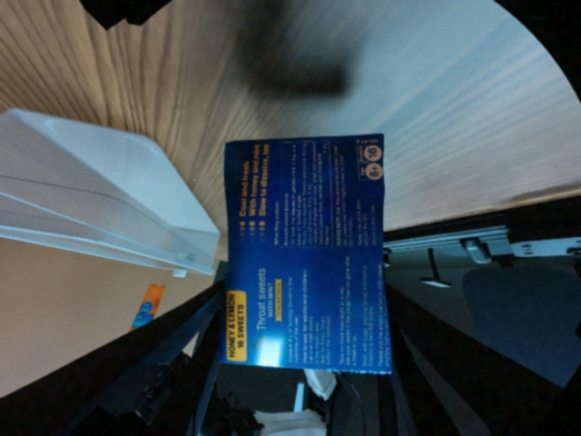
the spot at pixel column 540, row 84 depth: 8.8 cm
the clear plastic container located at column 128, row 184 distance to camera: 13.2 cm
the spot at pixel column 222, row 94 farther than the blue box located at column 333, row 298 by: 3.7 cm
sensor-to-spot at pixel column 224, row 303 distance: 8.0 cm
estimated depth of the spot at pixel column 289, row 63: 9.2 cm
